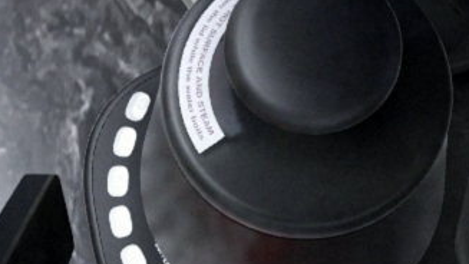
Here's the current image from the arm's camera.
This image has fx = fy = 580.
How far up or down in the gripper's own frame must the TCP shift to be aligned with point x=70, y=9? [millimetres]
down by 41 mm
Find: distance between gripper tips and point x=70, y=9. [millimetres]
268 mm
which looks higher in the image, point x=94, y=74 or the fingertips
point x=94, y=74
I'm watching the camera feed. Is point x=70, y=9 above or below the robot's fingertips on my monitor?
above
